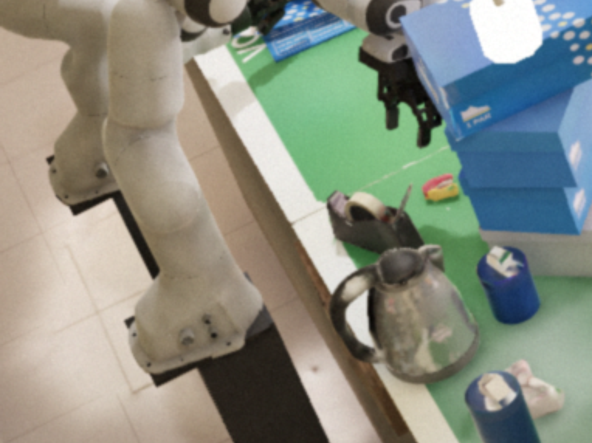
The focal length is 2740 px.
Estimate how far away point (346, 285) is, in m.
4.219
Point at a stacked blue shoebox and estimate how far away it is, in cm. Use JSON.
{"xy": [550, 126], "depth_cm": 411.6}
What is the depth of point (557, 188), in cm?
421.1
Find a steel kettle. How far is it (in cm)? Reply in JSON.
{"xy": [397, 287], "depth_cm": 420.1}
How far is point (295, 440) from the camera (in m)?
4.518
